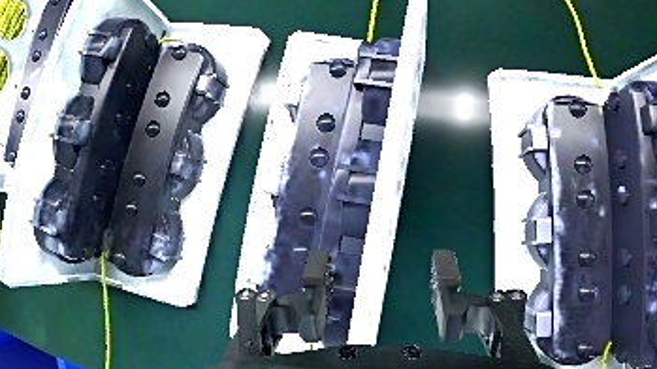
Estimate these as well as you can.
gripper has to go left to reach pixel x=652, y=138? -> No
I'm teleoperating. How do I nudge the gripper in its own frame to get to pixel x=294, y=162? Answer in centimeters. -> Left 4.4 cm, up 1.9 cm, forward 7.1 cm
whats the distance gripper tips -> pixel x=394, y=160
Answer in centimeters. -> 4.2 cm
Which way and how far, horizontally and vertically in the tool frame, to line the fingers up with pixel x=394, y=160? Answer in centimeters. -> Right 0.4 cm, up 4.1 cm
